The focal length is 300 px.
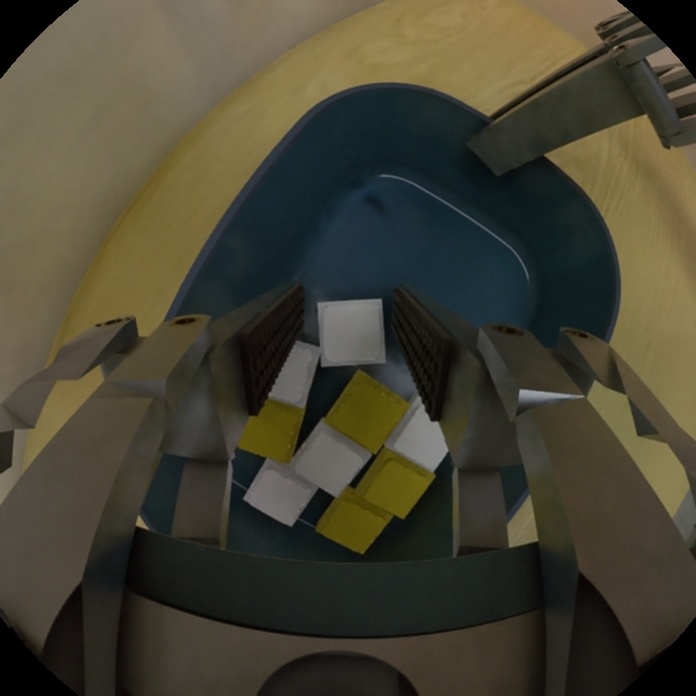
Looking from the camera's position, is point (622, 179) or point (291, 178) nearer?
point (291, 178)

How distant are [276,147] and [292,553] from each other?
19.3 centimetres

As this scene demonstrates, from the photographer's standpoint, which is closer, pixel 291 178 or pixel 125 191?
pixel 291 178

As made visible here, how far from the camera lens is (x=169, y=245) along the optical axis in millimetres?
157

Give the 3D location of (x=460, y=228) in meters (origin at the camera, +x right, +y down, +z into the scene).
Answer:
(0.063, -0.067, 0.153)

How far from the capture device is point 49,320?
0.471 ft

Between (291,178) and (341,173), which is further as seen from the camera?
(341,173)

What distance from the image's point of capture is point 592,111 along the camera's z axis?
0.056 meters

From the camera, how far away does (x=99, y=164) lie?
0.111 m

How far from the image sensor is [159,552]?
1.4 cm

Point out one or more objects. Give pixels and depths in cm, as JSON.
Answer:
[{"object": "white brick", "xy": [362, 323], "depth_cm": 14.1}, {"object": "yellow square brick", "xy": [376, 414], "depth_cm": 14.2}]

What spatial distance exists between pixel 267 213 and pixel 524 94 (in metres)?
0.123

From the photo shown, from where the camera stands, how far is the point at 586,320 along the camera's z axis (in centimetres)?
11.2

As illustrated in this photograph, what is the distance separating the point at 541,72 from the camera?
0.152 meters

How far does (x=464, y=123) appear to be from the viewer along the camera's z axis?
0.104m

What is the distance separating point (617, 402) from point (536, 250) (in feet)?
0.438

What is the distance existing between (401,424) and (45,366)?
0.274 m

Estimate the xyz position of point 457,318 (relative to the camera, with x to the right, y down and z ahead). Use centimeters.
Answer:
(2.7, -0.7, 7.3)
